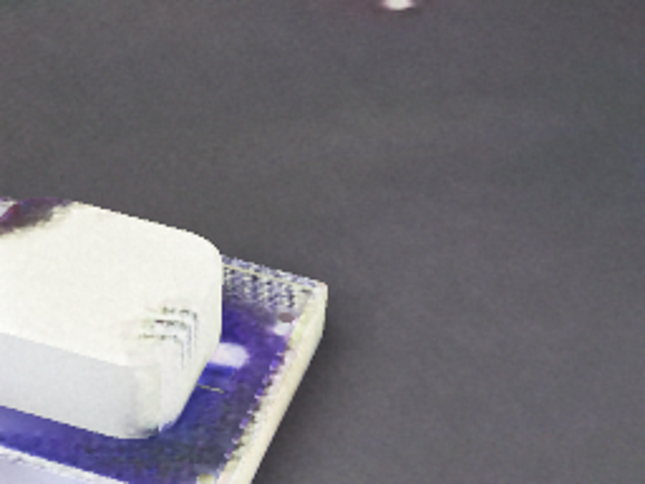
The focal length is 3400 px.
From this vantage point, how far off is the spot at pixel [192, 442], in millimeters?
The camera is 774 millimetres from the spot at pixel [192, 442].

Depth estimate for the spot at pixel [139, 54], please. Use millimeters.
912 millimetres or so.

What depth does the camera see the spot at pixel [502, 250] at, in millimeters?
The spot at pixel [502, 250] sits about 861 millimetres away.

